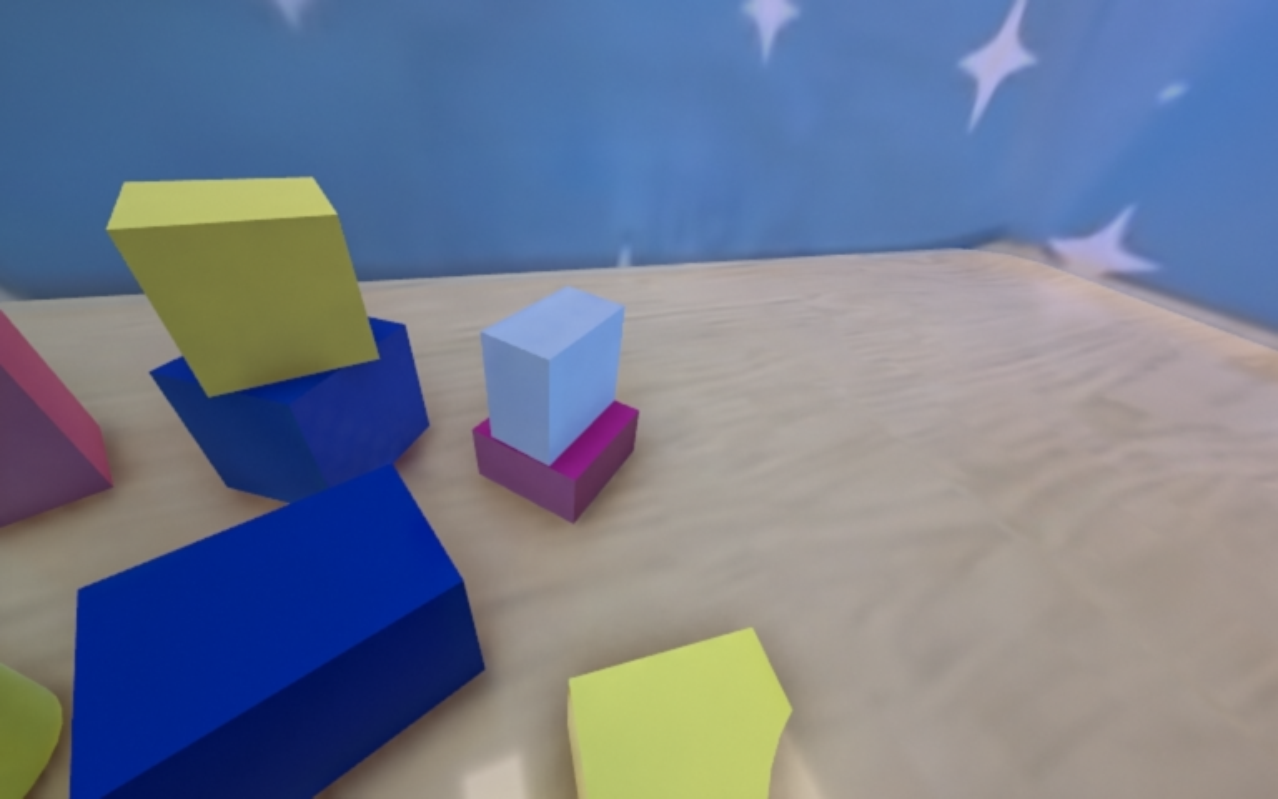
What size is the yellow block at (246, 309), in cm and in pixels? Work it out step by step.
True size ≈ 3.9 cm
Endpoints: (217, 179), (263, 384)
Size in the image = √((263 - 217)² + (384 - 179)²) = 210 px
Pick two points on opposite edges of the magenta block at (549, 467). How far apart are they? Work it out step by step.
True size ≈ 3.8 cm
Endpoints: (484, 477), (628, 456)
Size in the image = √((628 - 484)² + (477 - 456)²) = 146 px
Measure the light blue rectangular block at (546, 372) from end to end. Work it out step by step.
True size ≈ 4.0 cm
Endpoints: (537, 460), (556, 291)
Size in the image = √((556 - 537)² + (460 - 291)²) = 170 px
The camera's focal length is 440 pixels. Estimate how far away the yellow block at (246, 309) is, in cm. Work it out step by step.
Depth = focal length × true size / size in the image = 440 × 3.9 / 210 = 8.2 cm
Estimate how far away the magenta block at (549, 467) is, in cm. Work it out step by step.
Depth = focal length × true size / size in the image = 440 × 3.8 / 146 = 11.5 cm
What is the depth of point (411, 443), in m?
0.121
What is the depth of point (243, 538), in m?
0.063
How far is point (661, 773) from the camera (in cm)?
5.6
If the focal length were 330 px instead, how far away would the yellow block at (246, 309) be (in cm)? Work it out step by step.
Depth = focal length × true size / size in the image = 330 × 3.9 / 210 = 6.1 cm
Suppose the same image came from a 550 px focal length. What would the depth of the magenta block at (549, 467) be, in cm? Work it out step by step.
Depth = focal length × true size / size in the image = 550 × 3.8 / 146 = 14.3 cm
